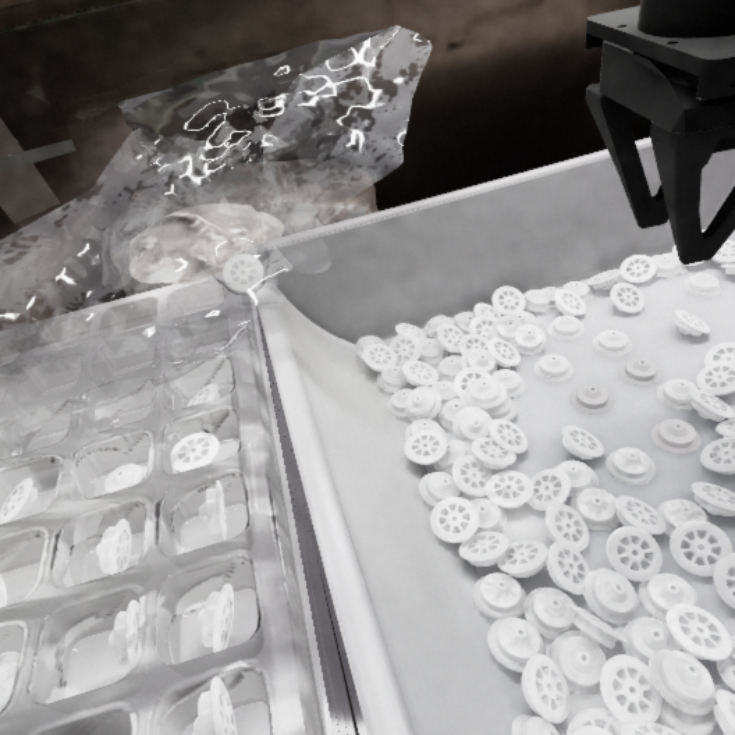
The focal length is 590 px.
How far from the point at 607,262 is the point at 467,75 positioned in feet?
0.753

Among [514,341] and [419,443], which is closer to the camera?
[419,443]

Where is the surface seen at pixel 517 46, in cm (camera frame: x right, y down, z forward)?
(14.5, -31.2, 57.9)

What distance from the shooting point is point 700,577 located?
317mm

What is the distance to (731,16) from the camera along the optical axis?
22.0 cm

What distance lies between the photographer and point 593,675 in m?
0.281

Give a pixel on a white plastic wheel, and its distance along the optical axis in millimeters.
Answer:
(582, 402), 414 millimeters

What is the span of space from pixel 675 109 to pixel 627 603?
0.752 ft

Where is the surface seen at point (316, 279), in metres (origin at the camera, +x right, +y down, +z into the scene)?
(-0.039, -0.069, 0.458)

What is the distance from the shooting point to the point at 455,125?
610 mm

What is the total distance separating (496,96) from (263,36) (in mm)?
239

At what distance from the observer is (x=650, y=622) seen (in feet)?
0.961

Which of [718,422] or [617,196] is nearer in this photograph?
[718,422]

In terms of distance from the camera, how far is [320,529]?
26.8 centimetres

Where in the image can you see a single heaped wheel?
(557,492)

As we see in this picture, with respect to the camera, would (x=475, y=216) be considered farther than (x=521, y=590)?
Yes

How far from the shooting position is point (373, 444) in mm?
389

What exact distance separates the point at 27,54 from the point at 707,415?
57.9 centimetres

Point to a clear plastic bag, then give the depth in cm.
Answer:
(219, 265), 39.5 cm

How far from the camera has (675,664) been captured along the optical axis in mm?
268
